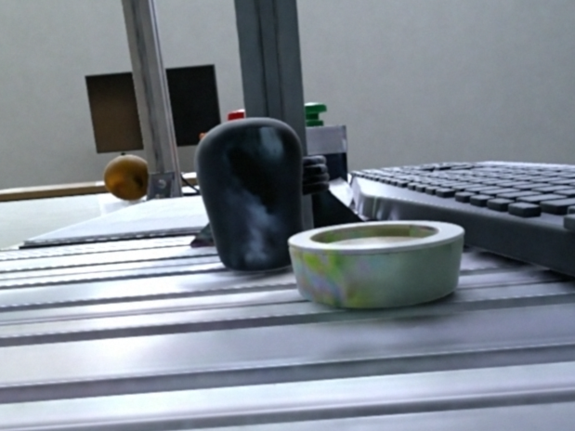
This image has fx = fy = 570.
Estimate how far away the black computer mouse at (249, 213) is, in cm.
21.2
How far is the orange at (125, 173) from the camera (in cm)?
69.7
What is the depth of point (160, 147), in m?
0.683
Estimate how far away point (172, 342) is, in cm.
14.7
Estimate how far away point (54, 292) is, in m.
0.221
